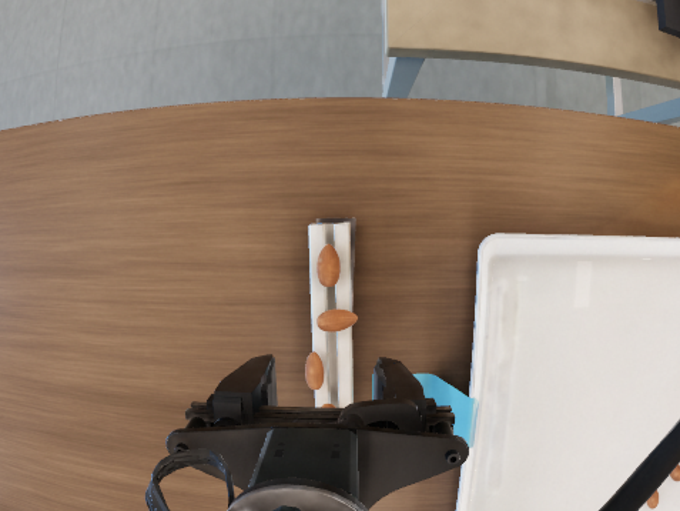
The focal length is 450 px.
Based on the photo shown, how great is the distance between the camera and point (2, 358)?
10.26 inches

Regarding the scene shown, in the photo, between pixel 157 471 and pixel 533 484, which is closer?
pixel 157 471

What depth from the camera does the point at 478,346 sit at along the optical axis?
0.688ft

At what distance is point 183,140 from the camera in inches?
9.30

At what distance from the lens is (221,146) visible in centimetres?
23.6

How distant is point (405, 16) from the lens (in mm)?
298

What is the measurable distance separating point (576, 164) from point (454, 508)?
0.23 meters

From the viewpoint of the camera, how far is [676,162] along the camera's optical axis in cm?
22.3

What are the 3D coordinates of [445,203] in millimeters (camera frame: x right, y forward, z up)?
(56, 234, 28)

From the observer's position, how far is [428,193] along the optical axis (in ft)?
0.77

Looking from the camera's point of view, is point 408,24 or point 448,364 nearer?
point 448,364

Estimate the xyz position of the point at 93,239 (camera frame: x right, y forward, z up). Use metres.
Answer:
(-0.149, 0.246, 0.010)

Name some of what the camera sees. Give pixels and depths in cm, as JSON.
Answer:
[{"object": "brown almond", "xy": [324, 261], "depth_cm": 21.1}]

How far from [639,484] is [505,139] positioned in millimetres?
195

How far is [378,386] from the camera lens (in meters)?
0.17

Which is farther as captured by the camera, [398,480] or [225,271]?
[225,271]

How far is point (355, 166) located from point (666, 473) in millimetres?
198

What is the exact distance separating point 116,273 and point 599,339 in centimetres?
29.1
